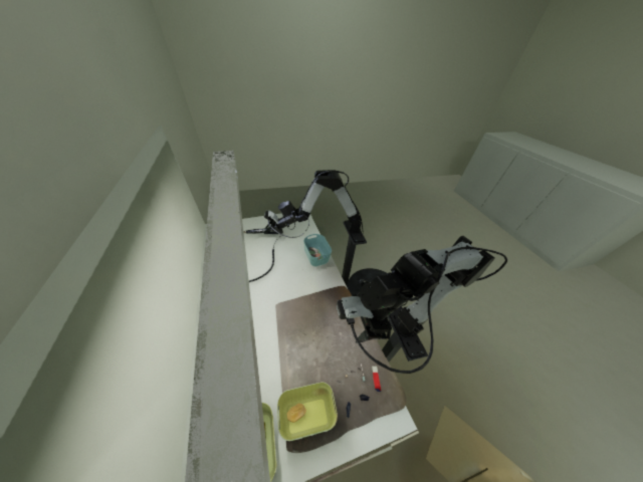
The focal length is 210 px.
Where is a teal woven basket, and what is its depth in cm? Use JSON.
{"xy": [319, 244], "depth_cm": 116.4}
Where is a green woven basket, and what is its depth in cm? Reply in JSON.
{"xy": [312, 423], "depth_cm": 63.1}
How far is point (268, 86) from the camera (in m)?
2.248
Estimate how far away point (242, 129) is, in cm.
246.5
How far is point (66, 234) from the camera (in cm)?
79.3
